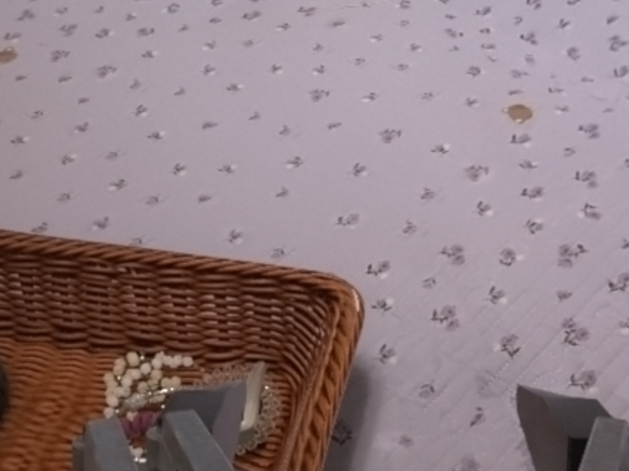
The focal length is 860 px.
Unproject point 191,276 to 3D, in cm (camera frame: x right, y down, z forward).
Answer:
(-6.7, 2.3, 47.1)

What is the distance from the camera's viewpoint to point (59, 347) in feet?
1.647

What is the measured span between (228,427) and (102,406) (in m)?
0.293

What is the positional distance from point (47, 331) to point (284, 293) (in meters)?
0.147

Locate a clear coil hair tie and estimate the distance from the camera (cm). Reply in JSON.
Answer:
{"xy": [269, 396], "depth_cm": 45.6}

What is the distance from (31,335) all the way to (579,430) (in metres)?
0.403

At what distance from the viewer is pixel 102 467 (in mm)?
129

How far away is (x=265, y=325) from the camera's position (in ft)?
1.551

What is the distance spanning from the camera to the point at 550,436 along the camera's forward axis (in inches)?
7.27

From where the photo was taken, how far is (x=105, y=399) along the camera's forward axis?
0.472 metres

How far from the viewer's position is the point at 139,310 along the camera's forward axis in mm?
486

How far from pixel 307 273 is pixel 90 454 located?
318mm

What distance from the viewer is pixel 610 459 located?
13.2cm

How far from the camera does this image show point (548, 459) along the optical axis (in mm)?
186

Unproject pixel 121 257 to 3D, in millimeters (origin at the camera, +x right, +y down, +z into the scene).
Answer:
(-106, 12, 479)
